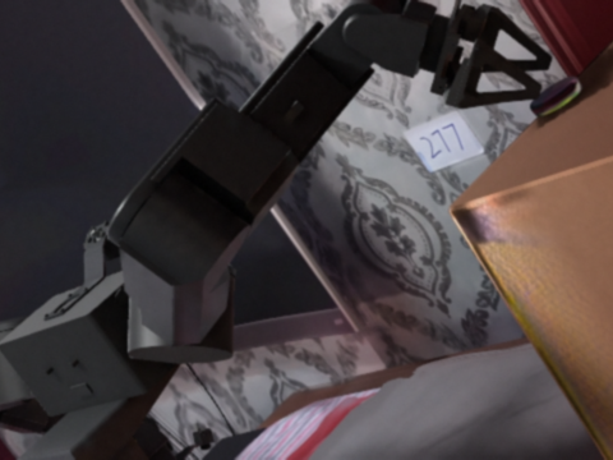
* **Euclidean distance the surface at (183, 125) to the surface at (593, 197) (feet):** 4.4
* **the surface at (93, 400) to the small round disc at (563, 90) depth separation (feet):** 1.4
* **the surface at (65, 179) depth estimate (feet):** 10.3
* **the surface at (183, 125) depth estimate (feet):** 9.0
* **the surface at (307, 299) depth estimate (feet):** 9.3
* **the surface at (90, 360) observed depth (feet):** 6.8
